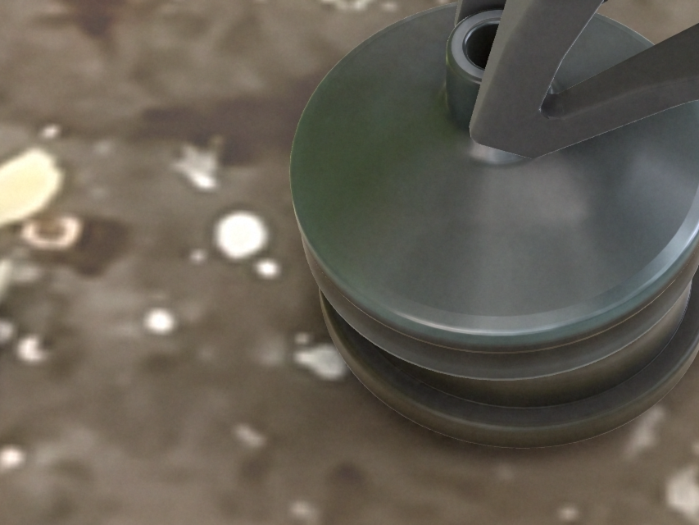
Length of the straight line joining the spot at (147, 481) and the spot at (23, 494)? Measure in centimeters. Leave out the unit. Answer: 2.5
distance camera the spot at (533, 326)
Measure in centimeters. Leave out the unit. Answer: 36.8
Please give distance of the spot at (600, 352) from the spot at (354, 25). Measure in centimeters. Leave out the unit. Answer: 12.6
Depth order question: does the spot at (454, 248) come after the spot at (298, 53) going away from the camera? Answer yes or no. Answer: no
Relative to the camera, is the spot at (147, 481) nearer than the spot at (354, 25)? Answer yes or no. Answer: yes
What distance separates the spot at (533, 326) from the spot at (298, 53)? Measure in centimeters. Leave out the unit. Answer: 12.4
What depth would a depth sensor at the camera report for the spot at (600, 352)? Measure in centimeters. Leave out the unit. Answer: 38.0
